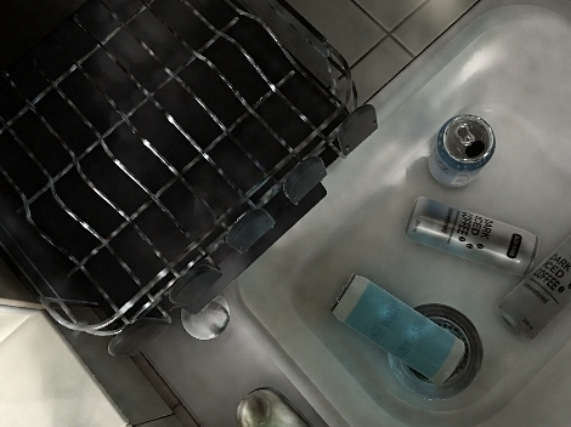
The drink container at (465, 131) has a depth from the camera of 67 cm.
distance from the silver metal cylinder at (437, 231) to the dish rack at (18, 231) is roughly 45 cm
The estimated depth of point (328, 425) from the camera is 55 cm.
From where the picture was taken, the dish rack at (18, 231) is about 58 cm away.
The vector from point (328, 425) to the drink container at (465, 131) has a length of 35 cm.
